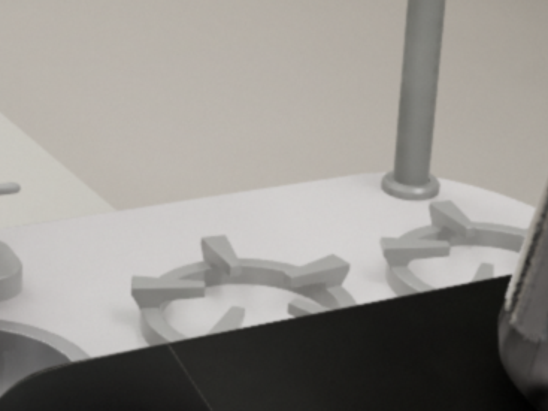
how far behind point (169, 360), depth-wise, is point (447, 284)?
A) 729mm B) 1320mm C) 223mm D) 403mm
A)

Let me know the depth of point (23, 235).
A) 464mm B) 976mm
B)

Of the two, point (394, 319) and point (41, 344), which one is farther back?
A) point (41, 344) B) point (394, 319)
A)

